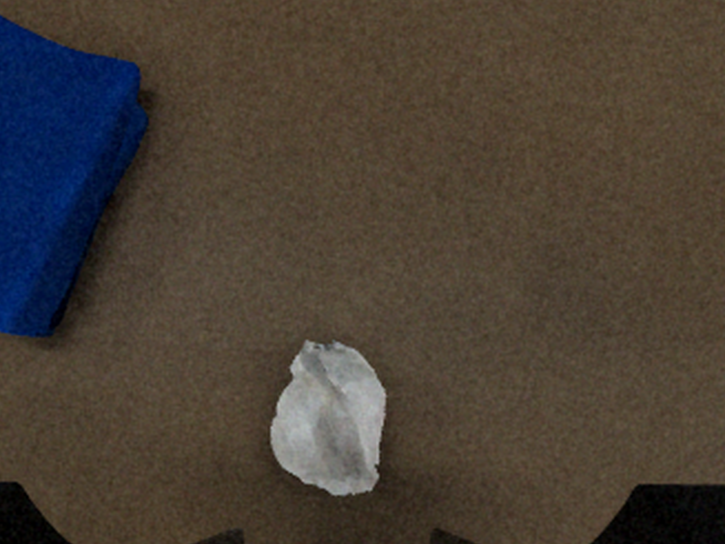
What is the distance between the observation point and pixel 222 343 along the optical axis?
0.23 metres

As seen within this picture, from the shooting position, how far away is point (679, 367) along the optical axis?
242mm

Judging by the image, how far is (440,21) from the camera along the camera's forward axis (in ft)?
1.01

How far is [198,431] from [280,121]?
21.2cm

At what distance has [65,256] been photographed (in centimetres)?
21.5

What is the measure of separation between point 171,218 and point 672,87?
0.36 metres

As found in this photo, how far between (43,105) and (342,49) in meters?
0.20

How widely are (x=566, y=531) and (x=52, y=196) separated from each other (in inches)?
13.97

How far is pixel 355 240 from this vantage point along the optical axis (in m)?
0.26

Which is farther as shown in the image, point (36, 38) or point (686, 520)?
point (36, 38)

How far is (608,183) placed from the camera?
27.8 centimetres

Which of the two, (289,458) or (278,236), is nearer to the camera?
(289,458)

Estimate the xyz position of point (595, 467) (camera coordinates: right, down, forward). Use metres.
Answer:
(0.141, 0.122, 0.220)

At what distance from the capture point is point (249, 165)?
0.873ft

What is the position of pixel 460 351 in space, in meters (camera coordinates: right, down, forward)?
(0.060, 0.054, 0.237)

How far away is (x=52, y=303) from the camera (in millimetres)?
212

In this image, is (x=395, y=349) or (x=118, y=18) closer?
(x=395, y=349)
